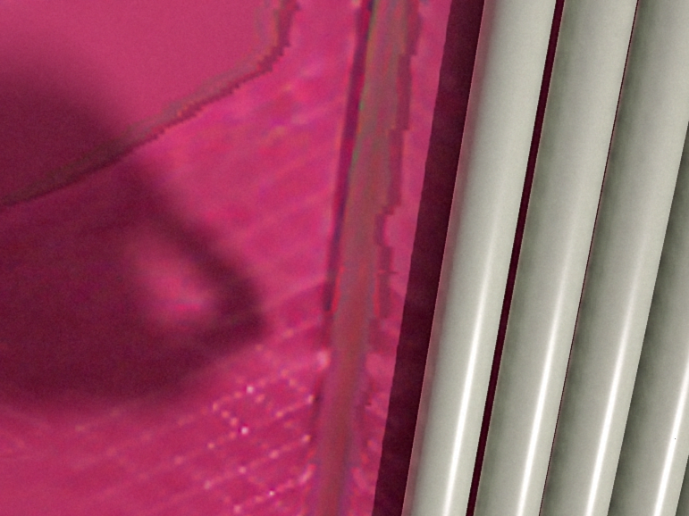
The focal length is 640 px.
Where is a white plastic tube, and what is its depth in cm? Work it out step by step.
Location: (508, 70)
Edges: (434, 311), (499, 321)
Apparent span = √((499 - 434)² + (321 - 311)²) = 66 px
Physical span ≈ 1.7 cm
Depth = focal length · physical span / apparent span = 640 · 1.7 / 66 = 16.5 cm
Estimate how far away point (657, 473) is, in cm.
16.7
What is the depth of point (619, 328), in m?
0.16
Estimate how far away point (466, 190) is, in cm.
15.9
